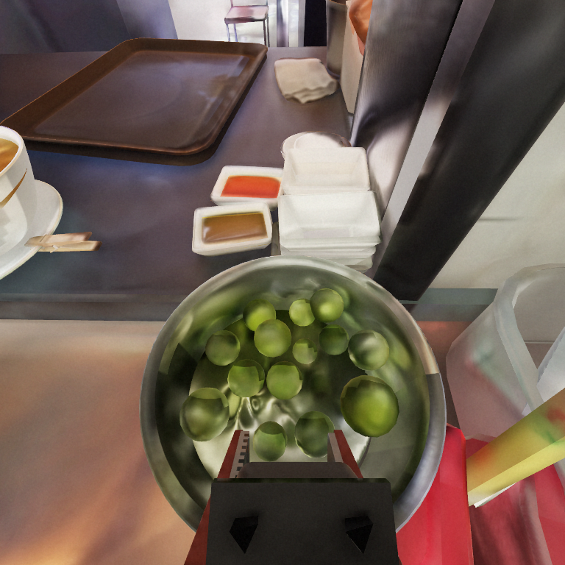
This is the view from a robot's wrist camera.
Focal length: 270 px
dist the dark serving tray seen at (186, 113) to the sauce dish seen at (353, 232) (centimetres): 40.5
the point at (427, 552) camera distance (centimetres): 11.5
the sauce dish seen at (353, 232) distance from lens (centimetres): 23.8
the lime seen at (366, 395) distance from lens (centimetres): 15.0
